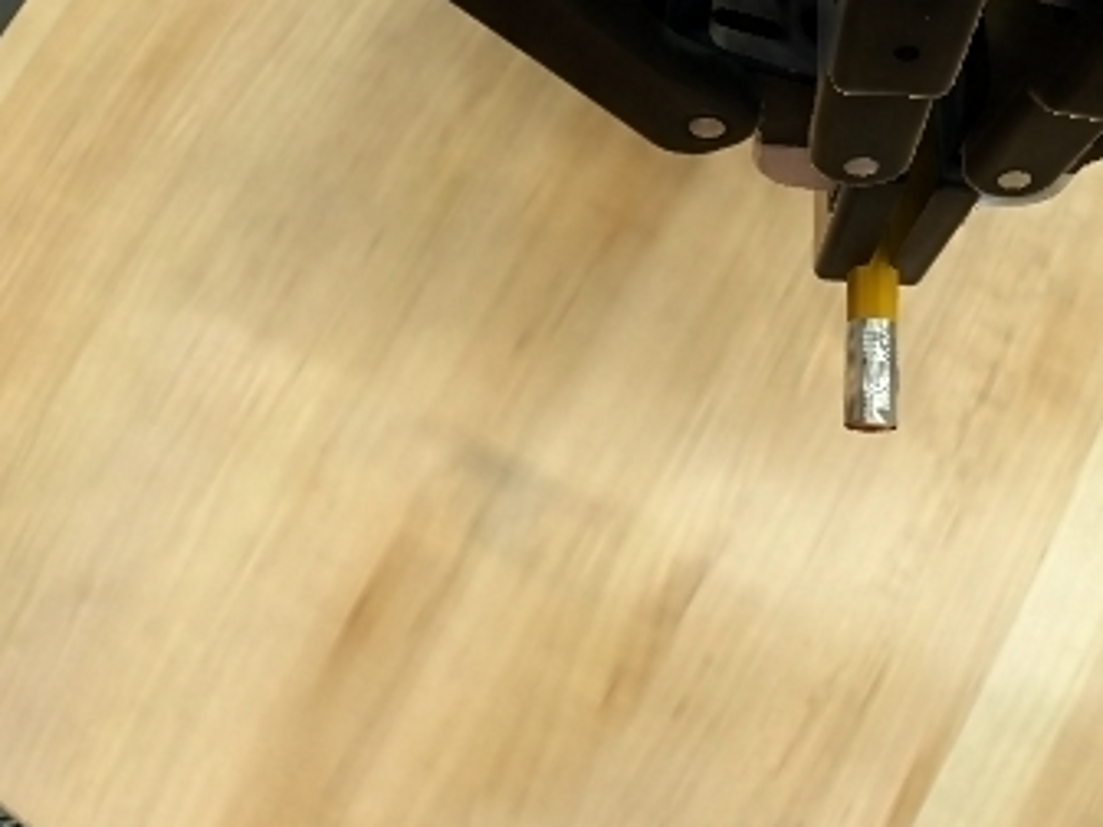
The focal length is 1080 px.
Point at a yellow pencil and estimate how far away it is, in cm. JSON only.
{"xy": [865, 283], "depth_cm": 15.4}
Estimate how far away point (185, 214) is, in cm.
28.7
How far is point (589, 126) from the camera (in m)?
0.296
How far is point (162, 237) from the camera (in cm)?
28.6
